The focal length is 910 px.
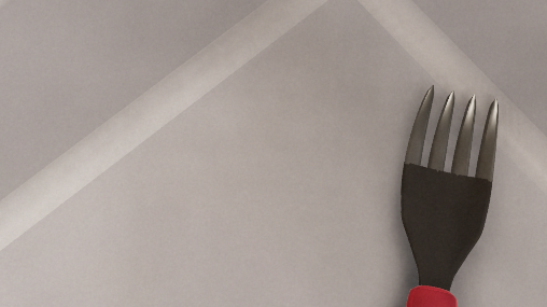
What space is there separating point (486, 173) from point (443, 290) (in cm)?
3.4

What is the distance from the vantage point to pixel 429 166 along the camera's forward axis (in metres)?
0.224

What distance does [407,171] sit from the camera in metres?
0.222

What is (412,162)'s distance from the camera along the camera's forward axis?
22.4cm

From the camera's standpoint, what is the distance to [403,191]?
220mm

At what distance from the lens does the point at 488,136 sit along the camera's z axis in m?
0.226

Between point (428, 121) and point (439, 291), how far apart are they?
4.4 cm

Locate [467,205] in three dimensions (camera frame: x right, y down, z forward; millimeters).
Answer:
(47, 13, 220)

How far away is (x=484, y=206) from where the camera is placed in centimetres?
22.0

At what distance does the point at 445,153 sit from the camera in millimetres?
226

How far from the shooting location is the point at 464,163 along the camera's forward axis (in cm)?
22.5

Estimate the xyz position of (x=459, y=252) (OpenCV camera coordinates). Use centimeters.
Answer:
(4.4, 2.3, 21.4)

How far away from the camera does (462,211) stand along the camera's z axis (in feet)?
0.720

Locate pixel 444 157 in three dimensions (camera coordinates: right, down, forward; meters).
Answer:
(0.042, 0.001, 0.225)

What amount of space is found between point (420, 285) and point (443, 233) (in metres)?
0.016

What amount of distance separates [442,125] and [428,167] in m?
0.011
